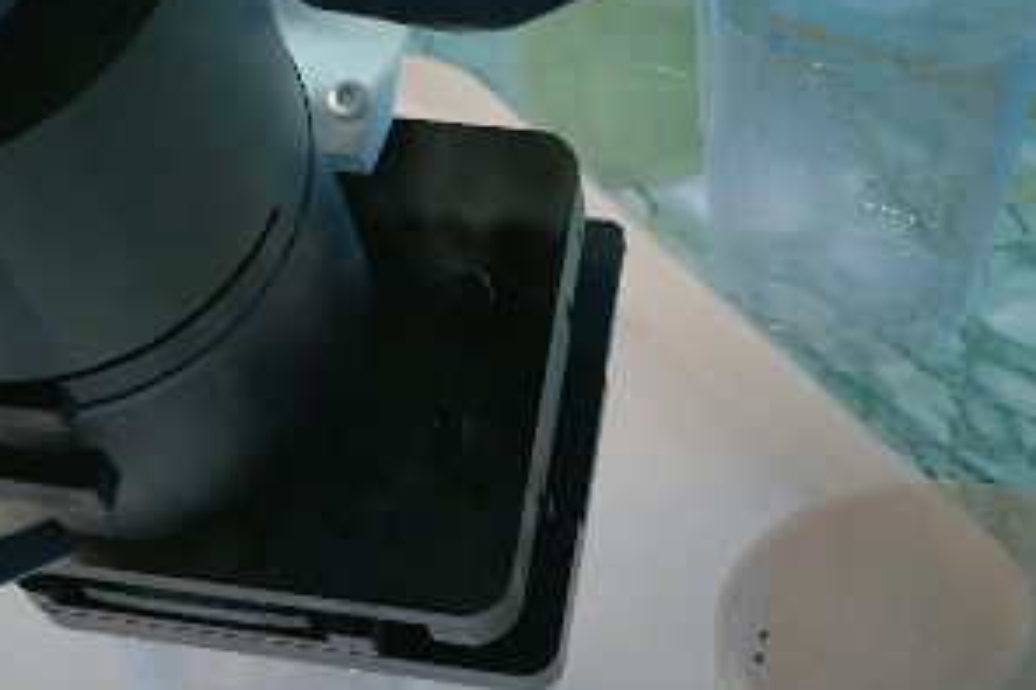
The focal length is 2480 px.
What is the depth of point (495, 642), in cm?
31.4
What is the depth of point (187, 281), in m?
0.25
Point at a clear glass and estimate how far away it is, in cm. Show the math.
Location: (929, 89)
Endpoints: (704, 141), (1021, 141)
Size in the image = 1021 - 704 = 317 px
True size ≈ 6.5 cm
Distance = focal length × true size / size in the image = 2480 × 6.5 / 317 = 50.9 cm
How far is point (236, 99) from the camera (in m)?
0.24
